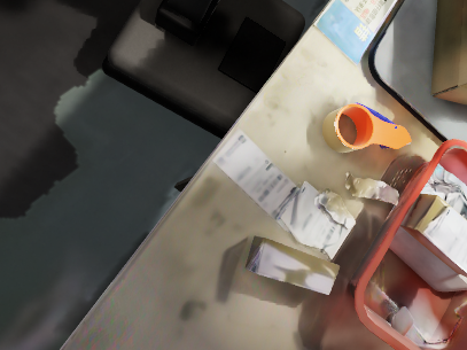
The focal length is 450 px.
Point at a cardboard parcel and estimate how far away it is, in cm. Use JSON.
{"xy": [305, 271], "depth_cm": 73.6}
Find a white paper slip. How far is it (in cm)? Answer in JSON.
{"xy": [242, 165], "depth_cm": 77.5}
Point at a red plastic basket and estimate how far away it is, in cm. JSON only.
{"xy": [454, 332], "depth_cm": 85.3}
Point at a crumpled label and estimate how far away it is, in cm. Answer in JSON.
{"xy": [320, 226], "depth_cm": 81.3}
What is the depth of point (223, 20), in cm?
136.5
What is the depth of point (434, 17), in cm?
92.1
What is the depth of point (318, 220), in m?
0.81
